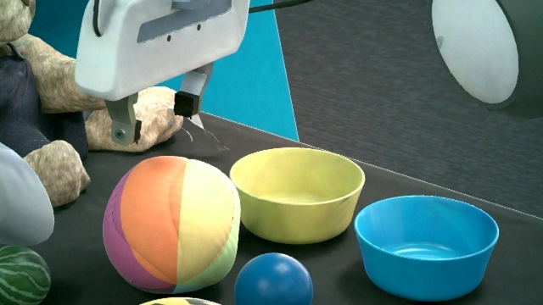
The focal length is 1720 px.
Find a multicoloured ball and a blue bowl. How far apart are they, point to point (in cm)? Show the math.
Multicoloured ball: at (153, 213), depth ≈ 132.2 cm
Blue bowl: at (436, 260), depth ≈ 134.4 cm
Difference across the image ≈ 22.3 cm
Depth difference = 134.4 - 132.2 = 2.2 cm
Straight-line distance = √(difference across the image² + depth difference²) = √(22.3² + 2.2²) = 22.4 cm
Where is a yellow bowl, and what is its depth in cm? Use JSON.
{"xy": [314, 180], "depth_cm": 153.7}
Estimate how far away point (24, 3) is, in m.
1.512
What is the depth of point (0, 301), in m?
1.330
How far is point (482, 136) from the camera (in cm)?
312.2
